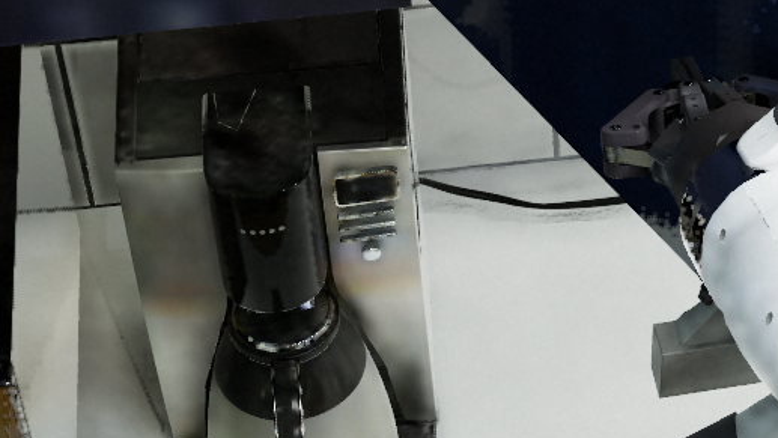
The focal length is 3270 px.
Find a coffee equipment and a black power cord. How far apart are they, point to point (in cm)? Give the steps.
Coffee equipment: pixel (265, 417), depth ≈ 247.1 cm
Black power cord: pixel (553, 206), depth ≈ 274.6 cm
Gap in the image plane ≈ 27.2 cm
Depth gap = 274.6 − 247.1 = 27.5 cm
Distance = √(gap in the image plane² + depth gap²) = √(27.2² + 27.5²) = 38.7 cm
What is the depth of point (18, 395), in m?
2.31
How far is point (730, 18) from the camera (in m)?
1.79
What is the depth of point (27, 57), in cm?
252.5
